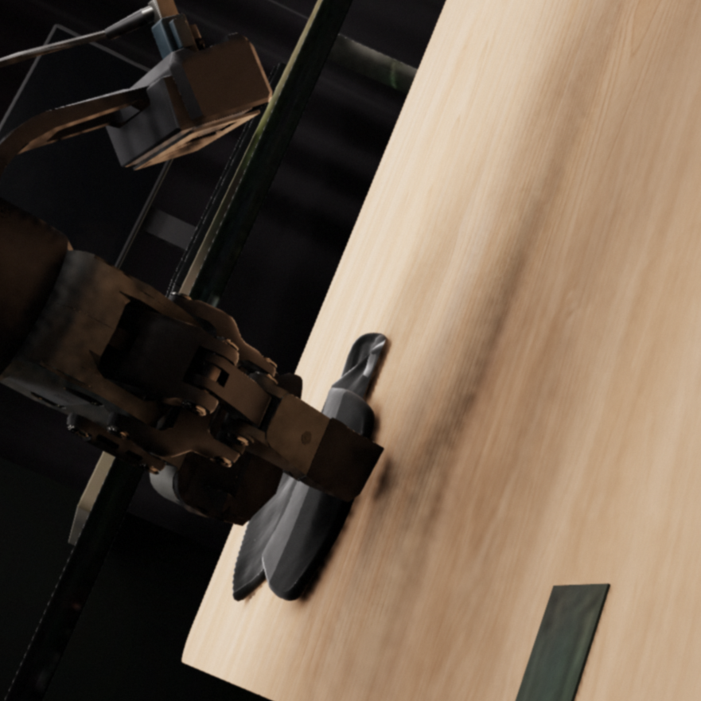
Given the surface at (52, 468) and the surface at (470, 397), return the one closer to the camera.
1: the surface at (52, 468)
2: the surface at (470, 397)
2

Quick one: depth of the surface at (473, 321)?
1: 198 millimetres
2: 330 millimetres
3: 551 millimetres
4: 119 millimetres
2

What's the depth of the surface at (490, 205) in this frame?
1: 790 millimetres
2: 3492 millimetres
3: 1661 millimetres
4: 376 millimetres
4

